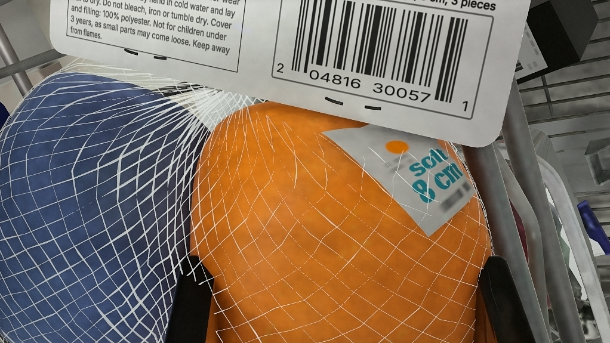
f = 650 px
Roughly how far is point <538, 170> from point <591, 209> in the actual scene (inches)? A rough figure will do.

26 inches

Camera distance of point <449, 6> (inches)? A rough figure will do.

4 inches

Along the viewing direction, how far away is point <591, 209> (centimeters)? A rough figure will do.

77 centimeters

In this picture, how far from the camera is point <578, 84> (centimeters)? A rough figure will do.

86 centimeters

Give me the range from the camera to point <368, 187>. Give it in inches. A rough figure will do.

5 inches

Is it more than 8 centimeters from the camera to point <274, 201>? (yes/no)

yes

